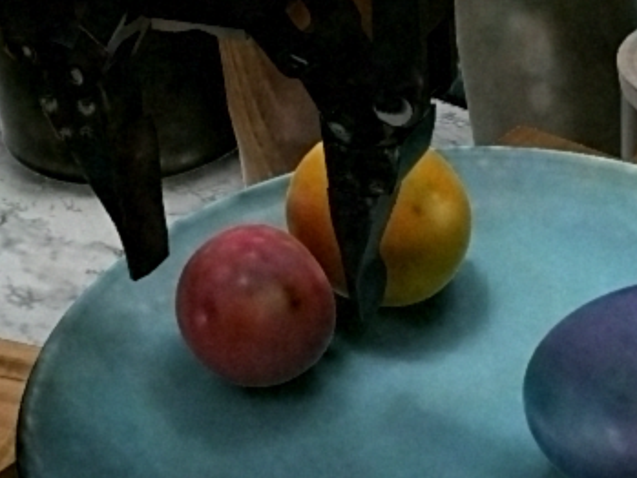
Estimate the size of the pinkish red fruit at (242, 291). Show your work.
True span ≈ 5.1 cm
Endpoints: (206, 242), (302, 371)
Span in the image = √((302 - 206)² + (371 - 242)²) = 161 px
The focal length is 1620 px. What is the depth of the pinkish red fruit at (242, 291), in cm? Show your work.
Distance = focal length × true span / span in the image = 1620 × 5.1 / 161 = 51.3 cm
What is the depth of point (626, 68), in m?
0.667
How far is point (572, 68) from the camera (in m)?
0.738
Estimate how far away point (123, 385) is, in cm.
51.4
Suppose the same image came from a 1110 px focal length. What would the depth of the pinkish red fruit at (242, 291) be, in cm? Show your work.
Distance = focal length × true span / span in the image = 1110 × 5.1 / 161 = 35.2 cm
